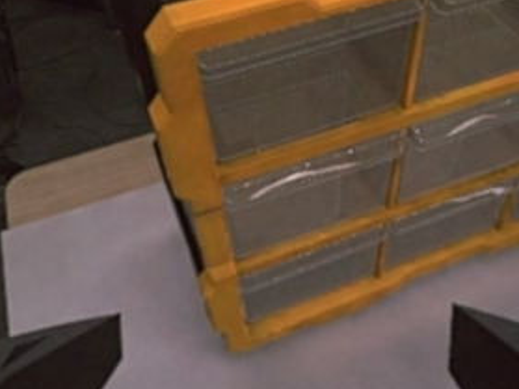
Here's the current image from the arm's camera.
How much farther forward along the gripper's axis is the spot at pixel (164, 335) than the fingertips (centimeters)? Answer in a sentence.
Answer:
Looking down the gripper's axis, the fingertips are behind the spot at pixel (164, 335) by 31.8 cm.
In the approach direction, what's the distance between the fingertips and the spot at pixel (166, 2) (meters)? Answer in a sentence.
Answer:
The fingertips would draw even with the spot at pixel (166, 2) after a forward move of 0.132 m.
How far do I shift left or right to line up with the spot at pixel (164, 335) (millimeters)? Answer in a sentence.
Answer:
Compared with the fingertips, the spot at pixel (164, 335) sits off to the side by 101 mm left.
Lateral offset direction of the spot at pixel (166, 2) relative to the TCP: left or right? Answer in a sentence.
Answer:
Relative to the end effector, the spot at pixel (166, 2) falls on the left.
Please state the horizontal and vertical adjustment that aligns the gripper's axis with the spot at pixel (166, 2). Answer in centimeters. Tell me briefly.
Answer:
You'd move 5.0 cm left and 7.9 cm up.
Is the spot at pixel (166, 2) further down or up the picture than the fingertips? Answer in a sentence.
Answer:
In the picture, the spot at pixel (166, 2) appears further up.
